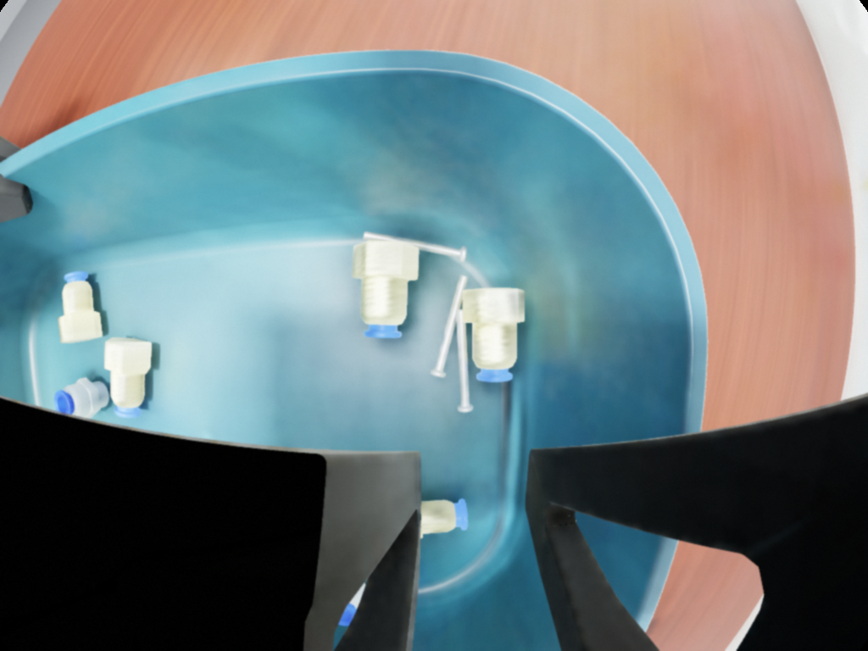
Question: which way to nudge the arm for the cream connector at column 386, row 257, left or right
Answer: Left

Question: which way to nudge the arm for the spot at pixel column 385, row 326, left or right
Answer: Left

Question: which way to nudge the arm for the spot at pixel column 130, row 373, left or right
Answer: Left

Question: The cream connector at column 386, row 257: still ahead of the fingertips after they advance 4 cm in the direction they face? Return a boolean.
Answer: False

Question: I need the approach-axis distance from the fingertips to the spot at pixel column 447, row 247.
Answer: Approximately 4.0 cm

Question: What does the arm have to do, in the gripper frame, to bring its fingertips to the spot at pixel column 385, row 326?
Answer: 2.2 cm to the left, 3.1 cm up, 2.8 cm forward

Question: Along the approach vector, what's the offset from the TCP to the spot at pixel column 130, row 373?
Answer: Approximately 1.9 cm

